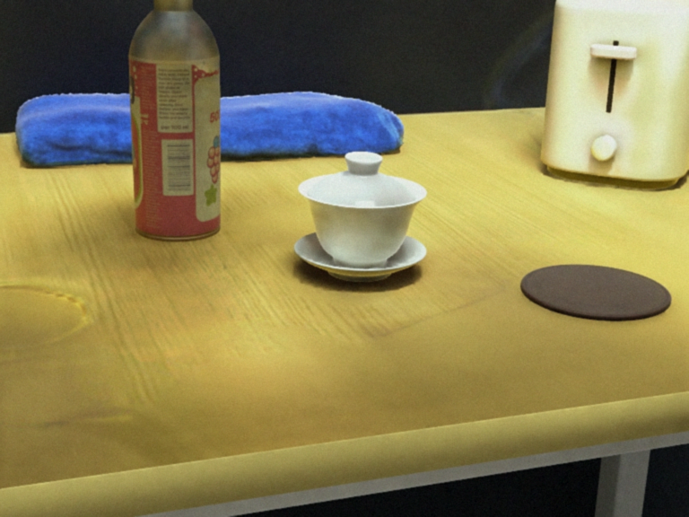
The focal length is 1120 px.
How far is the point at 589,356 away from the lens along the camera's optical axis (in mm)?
658

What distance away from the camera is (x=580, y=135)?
1.014m

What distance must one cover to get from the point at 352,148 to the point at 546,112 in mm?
190

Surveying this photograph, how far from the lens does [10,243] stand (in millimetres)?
822

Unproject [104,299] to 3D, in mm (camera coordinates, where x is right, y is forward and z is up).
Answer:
(-155, 723, -26)

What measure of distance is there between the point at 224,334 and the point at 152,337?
0.140 feet

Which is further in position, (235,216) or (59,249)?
(235,216)

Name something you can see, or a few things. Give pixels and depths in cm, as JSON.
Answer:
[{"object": "white teacup", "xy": [351, 226], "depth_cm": 73.9}, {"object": "blue towel", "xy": [265, 134], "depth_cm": 107.2}, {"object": "bottle", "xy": [171, 57], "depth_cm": 79.1}, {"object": "dark brown round coaster", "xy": [597, 293], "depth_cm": 74.7}]

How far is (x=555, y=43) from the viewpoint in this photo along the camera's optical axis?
3.331ft

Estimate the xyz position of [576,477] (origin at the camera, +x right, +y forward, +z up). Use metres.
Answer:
(0.332, 1.606, -0.313)

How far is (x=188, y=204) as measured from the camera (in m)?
0.828

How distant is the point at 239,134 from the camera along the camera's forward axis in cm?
106.3

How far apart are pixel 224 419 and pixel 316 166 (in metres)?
0.519

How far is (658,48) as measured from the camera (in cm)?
96.6

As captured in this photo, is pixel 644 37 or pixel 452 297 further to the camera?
pixel 644 37

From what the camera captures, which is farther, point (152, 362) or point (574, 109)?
point (574, 109)

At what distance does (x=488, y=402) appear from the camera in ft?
1.959

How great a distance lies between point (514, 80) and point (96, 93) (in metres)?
0.501
